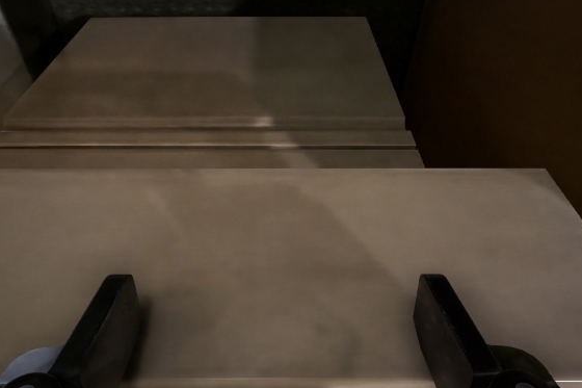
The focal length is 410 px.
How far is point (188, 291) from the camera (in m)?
0.14
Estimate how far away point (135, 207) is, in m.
0.17
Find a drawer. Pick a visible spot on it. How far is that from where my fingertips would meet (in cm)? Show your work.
Where the fingertips would meet: at (277, 272), depth ≈ 14.0 cm
Drawer: at (282, 99), depth ≈ 41.6 cm
Ahead = object depth - fingertip depth = 41.6 - 14.0 = 27.6 cm
Right of the fingertips ≈ 0.2 cm
Down from the fingertips ≈ -11.9 cm
Straight-line distance = √(ahead² + right² + down²) = √(27.6² + 0.2² + (-11.9)²) = 30.1 cm
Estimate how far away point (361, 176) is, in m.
0.18
